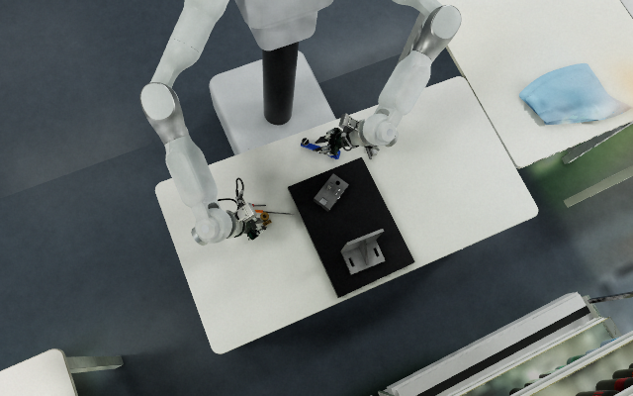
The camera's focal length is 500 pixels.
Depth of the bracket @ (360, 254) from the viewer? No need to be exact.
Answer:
The bracket @ (360, 254) sits about 1.6m away.
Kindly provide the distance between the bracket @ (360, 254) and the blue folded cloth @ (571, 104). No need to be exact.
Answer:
1.0m or so.
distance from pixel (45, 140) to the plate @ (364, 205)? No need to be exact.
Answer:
Around 1.7m, point to point.
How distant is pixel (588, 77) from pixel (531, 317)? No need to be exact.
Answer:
roughly 1.0m
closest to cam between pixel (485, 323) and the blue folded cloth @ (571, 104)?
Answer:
That's the blue folded cloth @ (571, 104).
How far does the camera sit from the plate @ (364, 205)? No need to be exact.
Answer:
It's roughly 1.7m from the lens.
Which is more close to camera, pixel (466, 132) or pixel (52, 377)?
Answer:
Pixel (52, 377) is nearer the lens.
